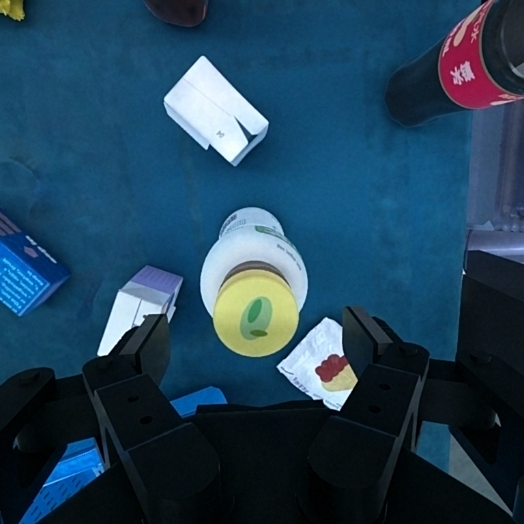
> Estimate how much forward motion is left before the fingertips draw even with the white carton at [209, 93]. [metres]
About 0.126 metres.
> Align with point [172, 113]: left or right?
Left.
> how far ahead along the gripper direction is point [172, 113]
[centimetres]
About 12.4 centimetres.
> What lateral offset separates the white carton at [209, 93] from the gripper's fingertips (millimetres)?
Left: 29 millimetres.
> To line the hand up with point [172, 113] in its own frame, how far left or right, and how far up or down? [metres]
Left: 0.055 metres, up: 0.106 metres.
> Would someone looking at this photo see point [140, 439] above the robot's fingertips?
No.
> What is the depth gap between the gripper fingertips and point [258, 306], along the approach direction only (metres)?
About 0.012 metres.
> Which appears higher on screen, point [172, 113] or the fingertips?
Point [172, 113].
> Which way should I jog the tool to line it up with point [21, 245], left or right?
Left.
